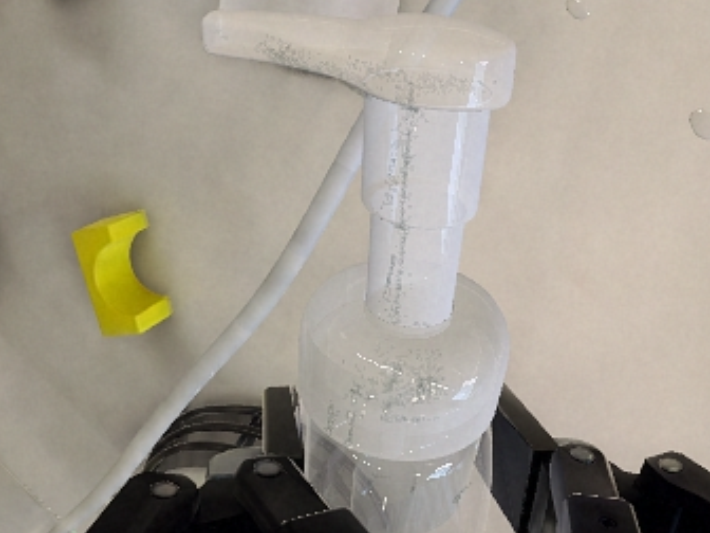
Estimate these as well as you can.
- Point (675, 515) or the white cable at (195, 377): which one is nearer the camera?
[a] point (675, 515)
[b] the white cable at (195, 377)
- a
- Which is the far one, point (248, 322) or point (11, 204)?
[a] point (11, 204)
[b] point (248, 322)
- a
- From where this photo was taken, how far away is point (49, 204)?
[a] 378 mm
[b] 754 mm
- a
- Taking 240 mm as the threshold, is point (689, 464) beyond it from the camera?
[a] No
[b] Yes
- a
